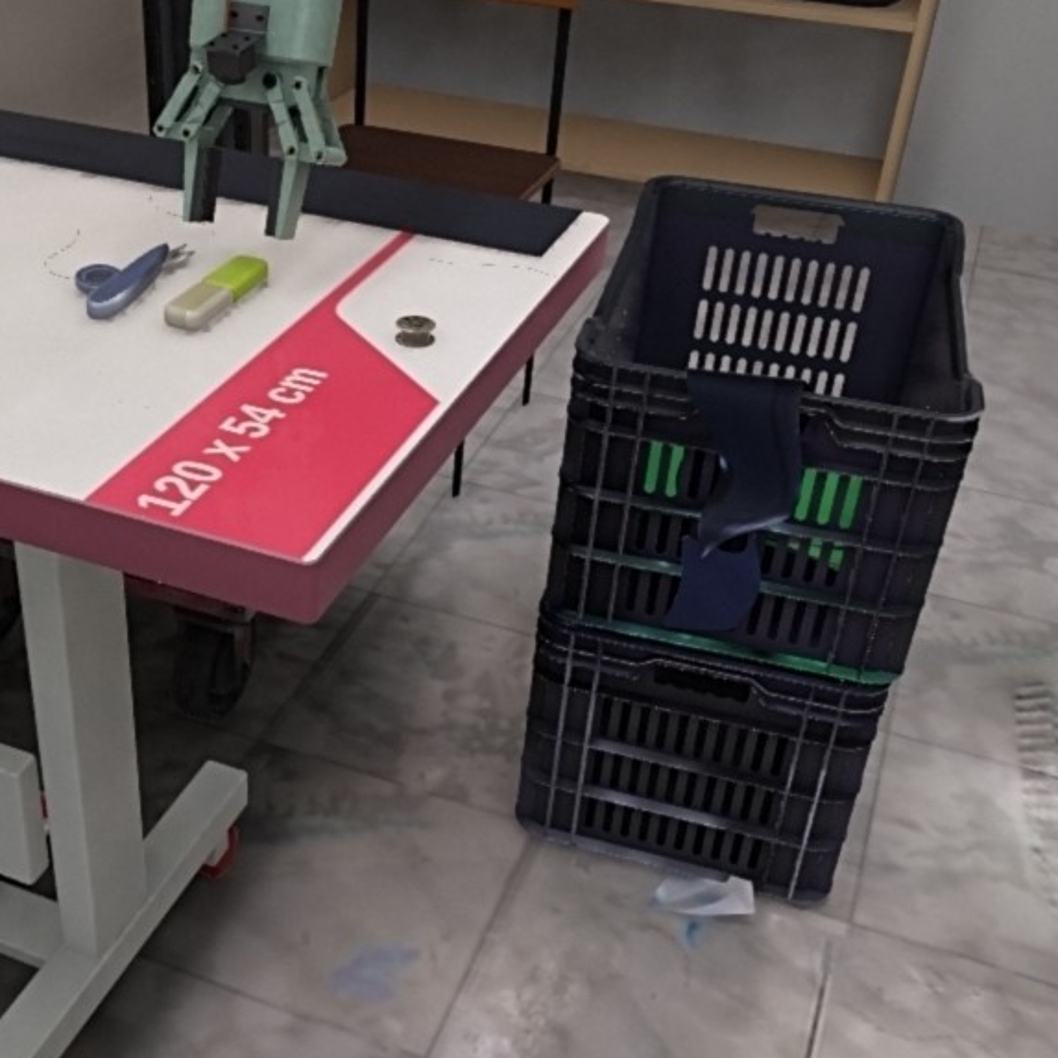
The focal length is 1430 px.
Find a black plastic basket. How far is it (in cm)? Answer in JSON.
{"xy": [601, 545], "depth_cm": 143.6}
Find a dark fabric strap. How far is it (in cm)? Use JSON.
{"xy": [763, 484], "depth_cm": 129.9}
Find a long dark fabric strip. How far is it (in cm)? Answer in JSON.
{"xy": [119, 163], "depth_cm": 116.9}
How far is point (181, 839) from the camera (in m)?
1.459
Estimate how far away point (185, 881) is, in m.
1.458
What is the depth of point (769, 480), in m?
1.295
